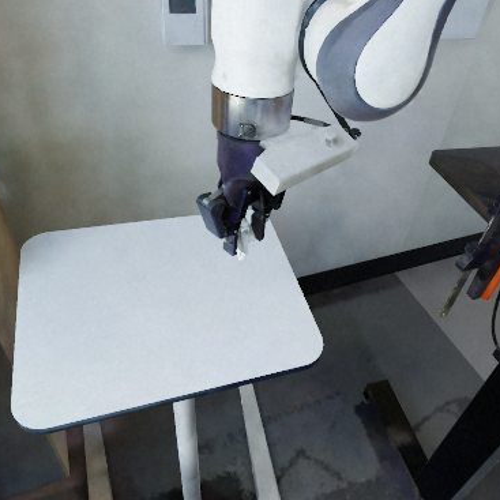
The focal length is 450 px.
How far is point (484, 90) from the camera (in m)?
1.276
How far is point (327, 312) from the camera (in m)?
1.503
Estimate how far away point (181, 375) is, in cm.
57.8
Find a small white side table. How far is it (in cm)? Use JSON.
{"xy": [160, 320], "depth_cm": 63.9}
